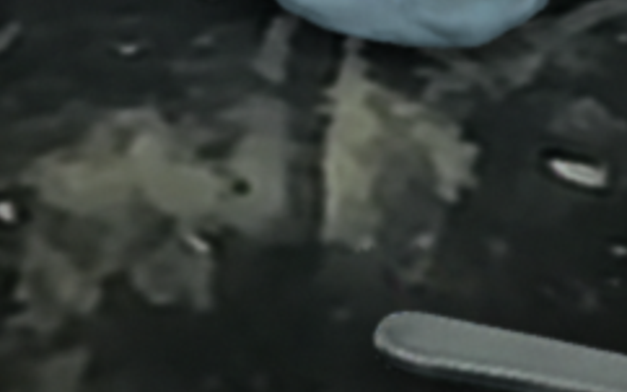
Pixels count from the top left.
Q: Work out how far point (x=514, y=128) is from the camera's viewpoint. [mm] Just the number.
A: 190
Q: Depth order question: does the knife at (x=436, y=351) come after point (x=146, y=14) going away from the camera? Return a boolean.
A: False
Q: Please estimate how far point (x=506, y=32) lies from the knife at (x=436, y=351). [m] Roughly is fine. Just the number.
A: 0.06
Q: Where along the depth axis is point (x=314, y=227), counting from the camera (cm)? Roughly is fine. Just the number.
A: 18
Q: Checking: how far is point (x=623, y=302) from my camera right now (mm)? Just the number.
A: 173
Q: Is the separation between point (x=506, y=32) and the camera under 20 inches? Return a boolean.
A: True
